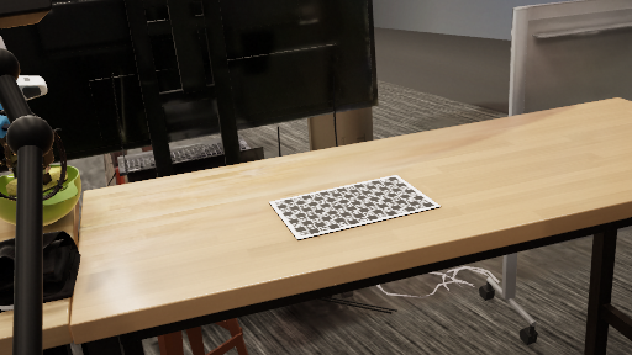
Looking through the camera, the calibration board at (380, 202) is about 1329 mm away.
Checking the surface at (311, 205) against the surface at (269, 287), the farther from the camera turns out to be the surface at (311, 205).
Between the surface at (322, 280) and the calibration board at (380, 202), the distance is 280 mm.
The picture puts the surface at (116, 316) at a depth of 1020 mm.
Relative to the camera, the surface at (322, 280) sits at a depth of 1107 mm.
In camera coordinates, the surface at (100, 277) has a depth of 1136 mm.
